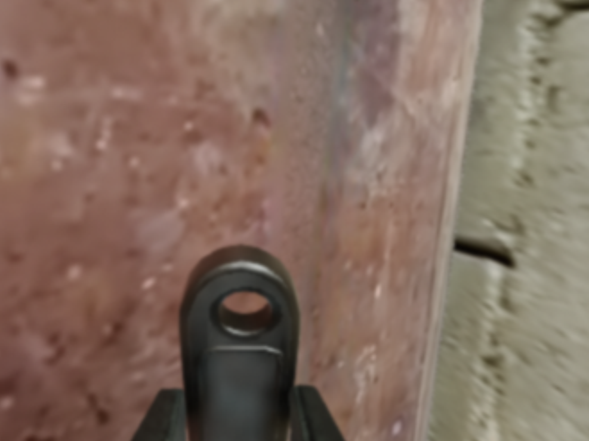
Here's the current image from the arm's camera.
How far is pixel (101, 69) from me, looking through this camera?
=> ~16.4 cm
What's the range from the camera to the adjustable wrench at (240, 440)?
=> ~10.4 cm
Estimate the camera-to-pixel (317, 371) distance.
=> ~29.6 cm
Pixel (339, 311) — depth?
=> ~29.8 cm
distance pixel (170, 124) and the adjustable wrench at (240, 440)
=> ~13.0 cm
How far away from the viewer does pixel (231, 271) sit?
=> ~8.0 cm
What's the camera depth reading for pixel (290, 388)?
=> ~9.7 cm
